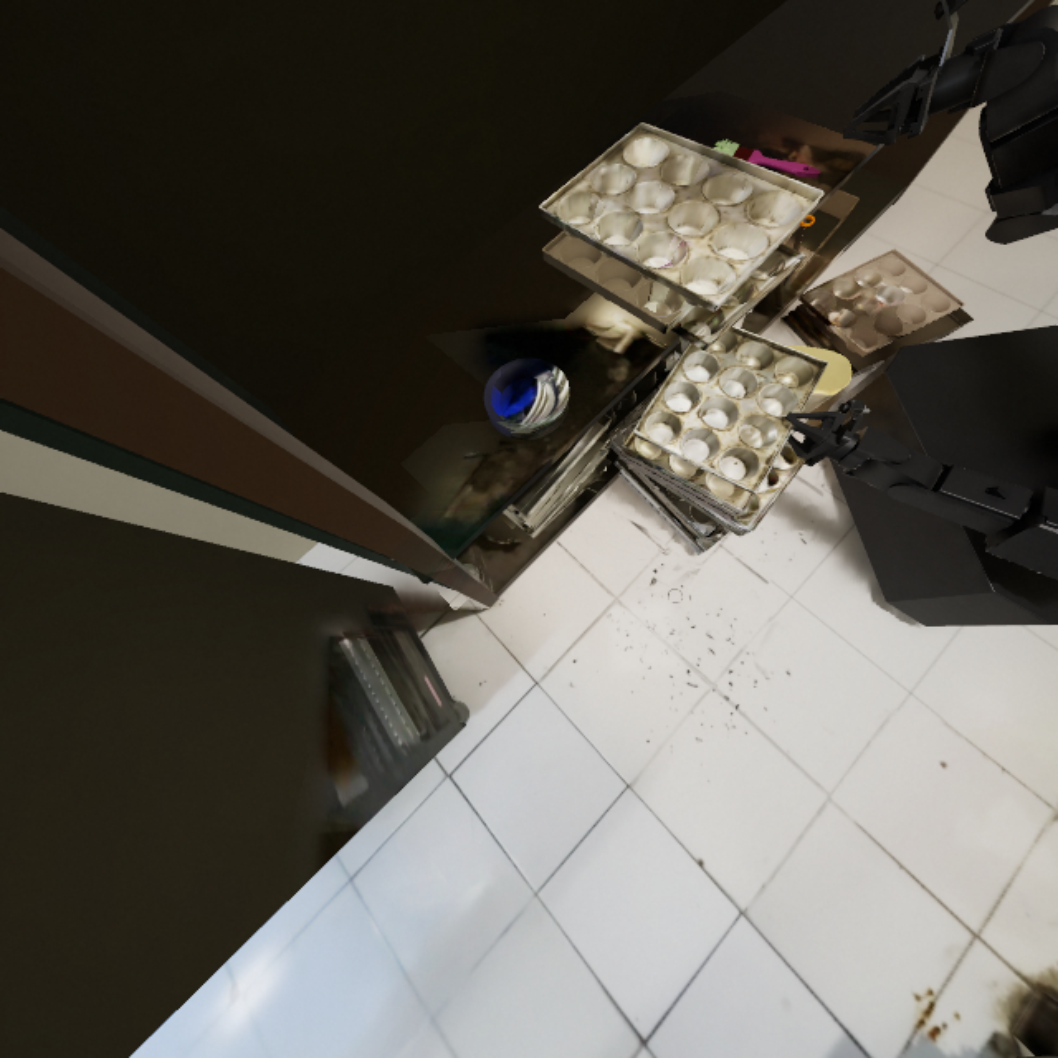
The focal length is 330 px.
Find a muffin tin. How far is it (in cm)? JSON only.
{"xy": [886, 285], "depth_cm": 99.8}
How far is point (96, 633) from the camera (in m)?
0.277
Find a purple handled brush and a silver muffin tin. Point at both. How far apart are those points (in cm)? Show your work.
Purple handled brush: pixel (779, 166), depth ~ 66.2 cm
Silver muffin tin: pixel (705, 414), depth ~ 72.3 cm
Gap in the image plane ~ 48.5 cm
Depth gap = 72.3 - 66.2 = 6.1 cm
Total distance = sqrt(gap in the image plane**2 + depth gap**2) = sqrt(48.5**2 + 6.1**2) = 48.9 cm
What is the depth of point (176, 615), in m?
0.344
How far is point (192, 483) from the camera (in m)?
0.216
